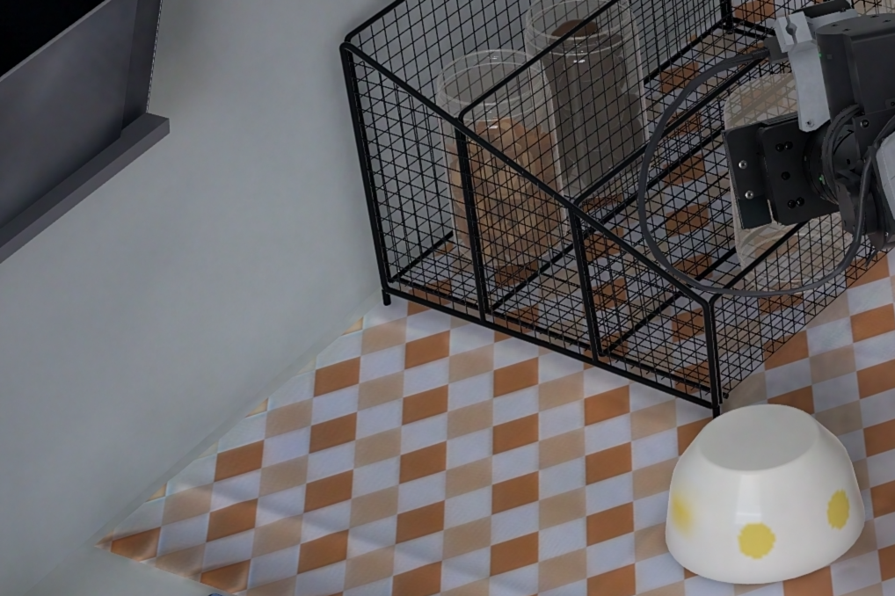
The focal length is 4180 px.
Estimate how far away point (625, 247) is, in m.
2.728
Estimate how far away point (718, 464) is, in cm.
260.8
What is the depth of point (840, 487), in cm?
262.2
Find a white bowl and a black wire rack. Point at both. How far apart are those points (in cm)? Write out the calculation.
White bowl: pixel (803, 493), depth ≈ 260.4 cm
Black wire rack: pixel (713, 363), depth ≈ 273.7 cm
Gap across the image ≈ 9.4 cm
Depth gap = 273.7 - 260.4 = 13.3 cm
Distance = √(gap across the image² + depth gap²) = √(9.4² + 13.3²) = 16.3 cm
